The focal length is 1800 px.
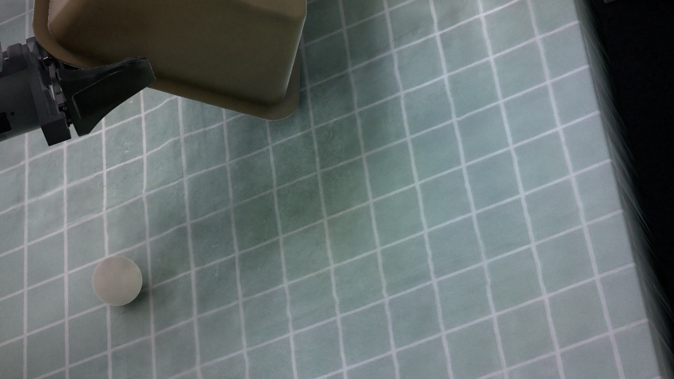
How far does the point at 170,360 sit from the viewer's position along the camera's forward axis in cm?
140.4

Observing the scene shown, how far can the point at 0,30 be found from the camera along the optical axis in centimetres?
173.5

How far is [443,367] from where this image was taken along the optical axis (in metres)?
1.287

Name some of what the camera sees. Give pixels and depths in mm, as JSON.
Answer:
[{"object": "white table tennis ball", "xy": [126, 279], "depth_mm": 1431}]

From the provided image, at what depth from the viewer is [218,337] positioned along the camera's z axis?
1.395 meters

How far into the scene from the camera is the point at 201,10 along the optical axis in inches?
55.34

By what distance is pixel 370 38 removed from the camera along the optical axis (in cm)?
150.6

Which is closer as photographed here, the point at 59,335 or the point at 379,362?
the point at 379,362

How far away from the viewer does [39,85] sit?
1382 millimetres

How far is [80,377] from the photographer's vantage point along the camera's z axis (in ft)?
4.714

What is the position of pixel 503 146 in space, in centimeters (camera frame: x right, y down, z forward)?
(12.7, -3.3, 137.8)

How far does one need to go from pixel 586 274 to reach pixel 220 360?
0.294m

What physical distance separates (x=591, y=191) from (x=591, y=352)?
13.5cm

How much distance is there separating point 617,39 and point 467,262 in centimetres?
109.9

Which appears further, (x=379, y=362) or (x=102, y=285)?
(x=102, y=285)

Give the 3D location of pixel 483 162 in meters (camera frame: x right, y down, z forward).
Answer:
(0.112, -0.020, 1.377)

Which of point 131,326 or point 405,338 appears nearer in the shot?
point 405,338

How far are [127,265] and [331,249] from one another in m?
0.169
